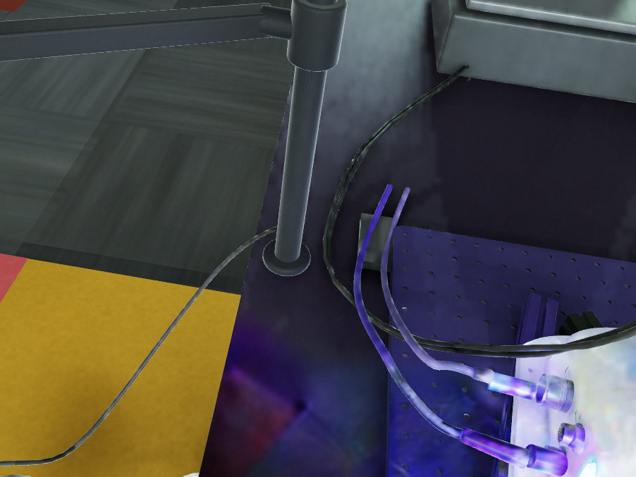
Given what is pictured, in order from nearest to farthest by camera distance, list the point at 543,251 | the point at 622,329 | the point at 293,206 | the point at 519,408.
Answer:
the point at 622,329, the point at 519,408, the point at 293,206, the point at 543,251

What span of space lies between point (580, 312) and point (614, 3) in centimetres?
54.5

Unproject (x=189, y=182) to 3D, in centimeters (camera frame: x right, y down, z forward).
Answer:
(-38.7, -16.8, 193.2)

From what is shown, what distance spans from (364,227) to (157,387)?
0.927 m

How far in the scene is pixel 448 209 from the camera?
28.90 inches

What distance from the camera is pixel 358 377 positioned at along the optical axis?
1.856 ft

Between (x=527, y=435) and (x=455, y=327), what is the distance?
14.0cm

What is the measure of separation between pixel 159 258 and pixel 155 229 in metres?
0.109

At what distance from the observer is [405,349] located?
0.576 m

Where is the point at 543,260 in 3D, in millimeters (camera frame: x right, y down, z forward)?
(234, 22, 676)

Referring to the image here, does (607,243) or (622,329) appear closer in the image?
(622,329)

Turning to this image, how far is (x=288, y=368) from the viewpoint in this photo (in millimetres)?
563

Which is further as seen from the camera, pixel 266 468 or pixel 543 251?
pixel 543 251

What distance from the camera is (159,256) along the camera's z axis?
5.616 feet

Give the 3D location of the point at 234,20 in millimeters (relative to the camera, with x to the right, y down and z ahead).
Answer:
(-60, -155, 452)

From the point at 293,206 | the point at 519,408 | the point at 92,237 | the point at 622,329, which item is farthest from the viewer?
the point at 92,237

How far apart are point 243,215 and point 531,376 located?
141.4cm

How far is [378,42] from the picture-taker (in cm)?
99.4

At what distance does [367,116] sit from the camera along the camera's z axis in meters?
0.846

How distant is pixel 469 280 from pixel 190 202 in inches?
52.89

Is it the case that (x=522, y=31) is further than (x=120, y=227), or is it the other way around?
(x=120, y=227)

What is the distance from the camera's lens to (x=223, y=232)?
1803mm

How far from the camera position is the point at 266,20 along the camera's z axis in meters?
0.460
